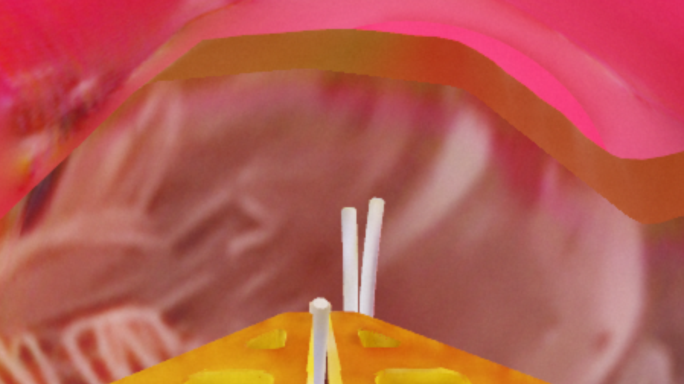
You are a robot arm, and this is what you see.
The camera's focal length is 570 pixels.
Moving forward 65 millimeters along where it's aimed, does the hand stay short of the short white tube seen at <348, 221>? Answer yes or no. no
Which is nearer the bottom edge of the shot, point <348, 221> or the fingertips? the fingertips
